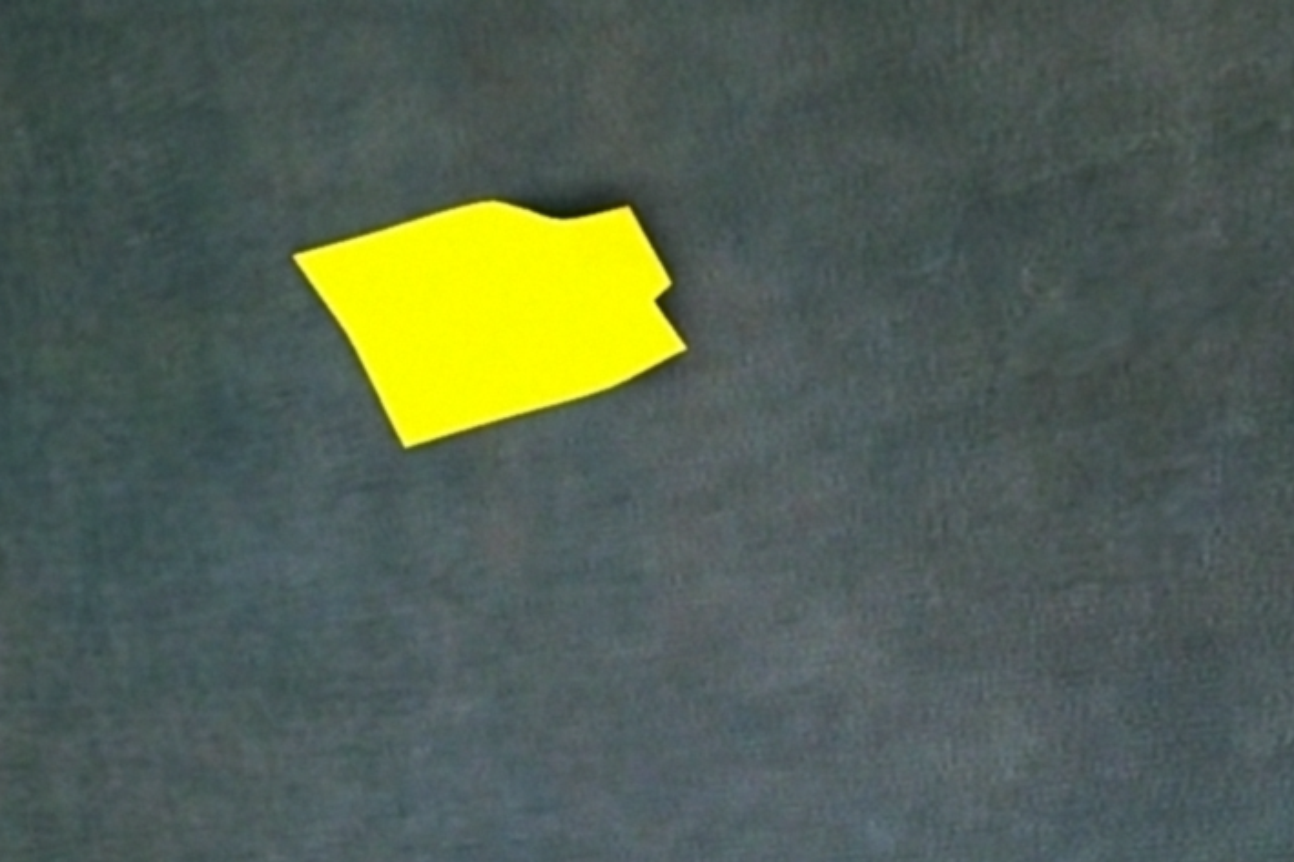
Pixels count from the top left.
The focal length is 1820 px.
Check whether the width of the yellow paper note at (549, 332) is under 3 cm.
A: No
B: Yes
A
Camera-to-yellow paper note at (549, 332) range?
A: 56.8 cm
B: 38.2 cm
B
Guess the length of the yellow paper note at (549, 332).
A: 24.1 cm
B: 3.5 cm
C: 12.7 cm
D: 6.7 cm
D
